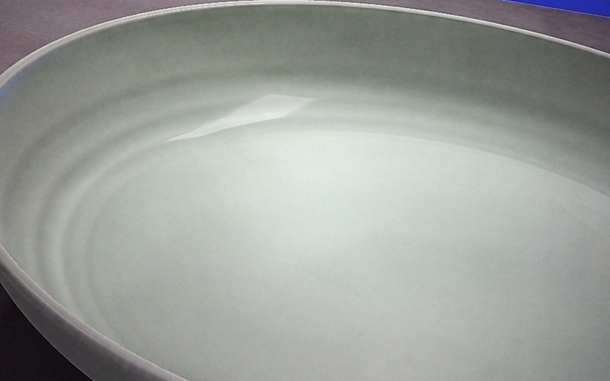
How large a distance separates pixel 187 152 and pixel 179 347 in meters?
0.084

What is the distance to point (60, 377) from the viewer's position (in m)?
0.312

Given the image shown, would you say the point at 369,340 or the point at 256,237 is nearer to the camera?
the point at 369,340

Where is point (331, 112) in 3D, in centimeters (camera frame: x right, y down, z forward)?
(0.7, -2.0, 42.0)

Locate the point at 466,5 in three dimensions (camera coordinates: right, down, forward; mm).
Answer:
(50, -57, 519)

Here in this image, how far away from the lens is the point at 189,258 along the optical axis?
35.0 cm

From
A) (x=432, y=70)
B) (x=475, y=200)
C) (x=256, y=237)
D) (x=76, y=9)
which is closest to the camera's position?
(x=256, y=237)

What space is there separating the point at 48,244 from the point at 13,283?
53 millimetres

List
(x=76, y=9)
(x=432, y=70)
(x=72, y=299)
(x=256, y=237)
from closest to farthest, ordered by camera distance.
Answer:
(x=72, y=299) < (x=256, y=237) < (x=432, y=70) < (x=76, y=9)

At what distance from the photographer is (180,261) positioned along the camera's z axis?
0.348 metres

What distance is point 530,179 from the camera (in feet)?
1.334

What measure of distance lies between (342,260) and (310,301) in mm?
20

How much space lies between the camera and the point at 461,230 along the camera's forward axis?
37.8 centimetres

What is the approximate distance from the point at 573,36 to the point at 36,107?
0.199 m

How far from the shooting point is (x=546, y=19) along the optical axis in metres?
0.517

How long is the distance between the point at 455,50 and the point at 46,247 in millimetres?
137

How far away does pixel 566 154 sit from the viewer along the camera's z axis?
416 millimetres

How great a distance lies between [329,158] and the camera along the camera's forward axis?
401mm

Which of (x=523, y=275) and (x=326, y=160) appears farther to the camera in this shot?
(x=326, y=160)

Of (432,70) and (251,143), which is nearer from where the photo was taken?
(251,143)

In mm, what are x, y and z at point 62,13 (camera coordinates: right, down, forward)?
(-68, -49, 467)

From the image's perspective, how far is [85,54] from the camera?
0.386 m
